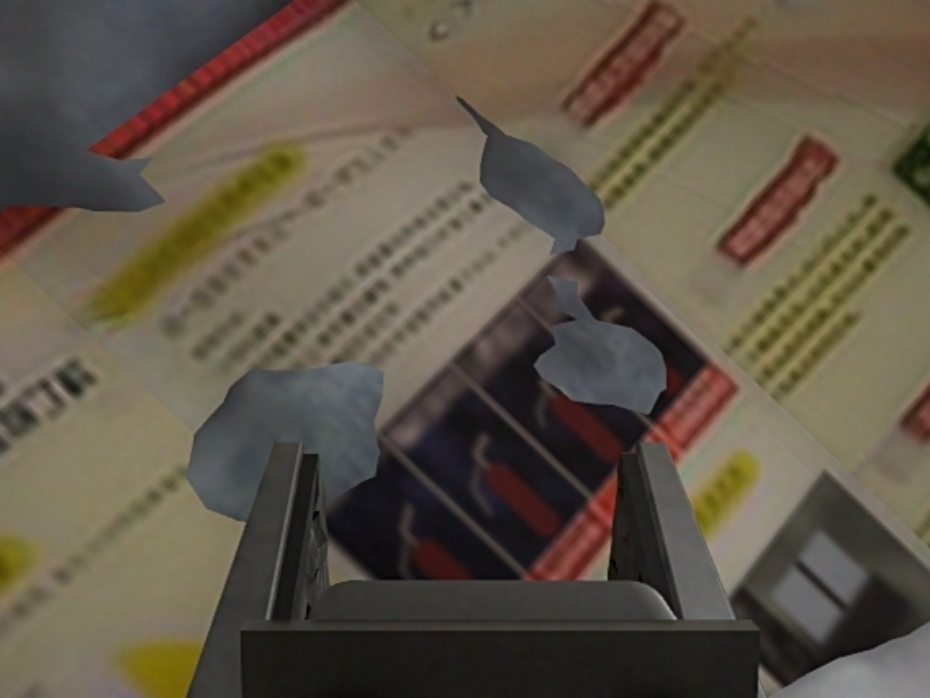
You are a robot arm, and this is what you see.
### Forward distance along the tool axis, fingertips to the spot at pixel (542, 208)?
4.3 inches

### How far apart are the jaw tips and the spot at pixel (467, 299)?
3.5 inches

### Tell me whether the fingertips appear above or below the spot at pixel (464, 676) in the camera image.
above

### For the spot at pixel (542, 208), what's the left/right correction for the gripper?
0.7 inches to the right

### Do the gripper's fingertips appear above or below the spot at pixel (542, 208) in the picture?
below

